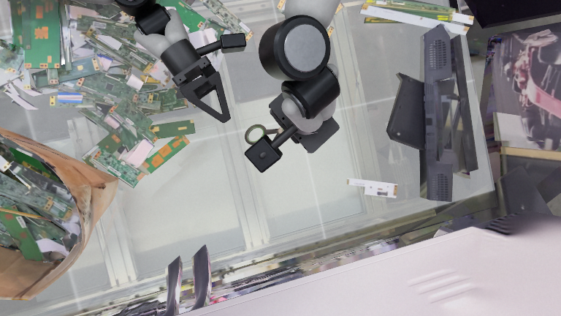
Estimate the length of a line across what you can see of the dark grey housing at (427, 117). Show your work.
Physical size ~ 40.3 cm
Opposite edges: (420, 57), (439, 201)
Size in pixels = sqrt((439 - 420)**2 + (201 - 57)**2) = 145 px
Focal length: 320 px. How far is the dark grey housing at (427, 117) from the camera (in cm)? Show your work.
Distance = focal length * physical size / size in pixels = 320 * 40.3 / 145 = 88.9 cm
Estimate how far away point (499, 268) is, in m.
0.460
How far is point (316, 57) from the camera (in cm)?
32.3
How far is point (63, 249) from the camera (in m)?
0.674
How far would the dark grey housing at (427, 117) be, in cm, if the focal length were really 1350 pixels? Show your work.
Distance = focal length * physical size / size in pixels = 1350 * 40.3 / 145 = 375.2 cm
